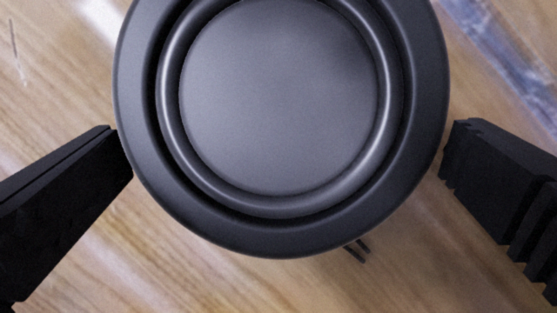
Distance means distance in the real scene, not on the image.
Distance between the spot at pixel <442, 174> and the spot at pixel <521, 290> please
173 millimetres.
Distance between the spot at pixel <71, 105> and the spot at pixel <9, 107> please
39 millimetres.
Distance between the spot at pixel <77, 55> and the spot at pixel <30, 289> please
160 millimetres.
